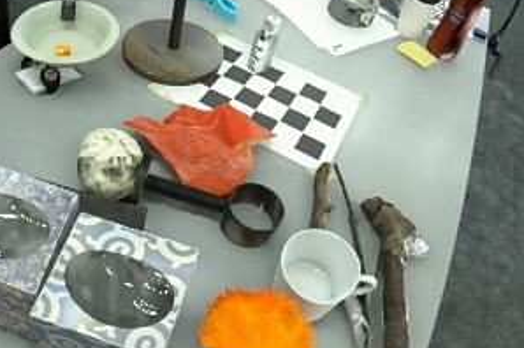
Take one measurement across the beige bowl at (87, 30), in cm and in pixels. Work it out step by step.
Real span ~ 15.8 cm
Opposite edges: (10, 34), (119, 34)
Span in the image = 119 - 10 = 109 px
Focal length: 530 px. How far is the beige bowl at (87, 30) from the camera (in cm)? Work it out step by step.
Distance from the camera = focal length * real span / span in the image = 530 * 15.8 / 109 = 76.8 cm
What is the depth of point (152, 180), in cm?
61.4
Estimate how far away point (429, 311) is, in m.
0.59
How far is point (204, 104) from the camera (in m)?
0.80
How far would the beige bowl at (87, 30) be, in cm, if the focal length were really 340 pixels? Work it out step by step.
Distance from the camera = focal length * real span / span in the image = 340 * 15.8 / 109 = 49.3 cm
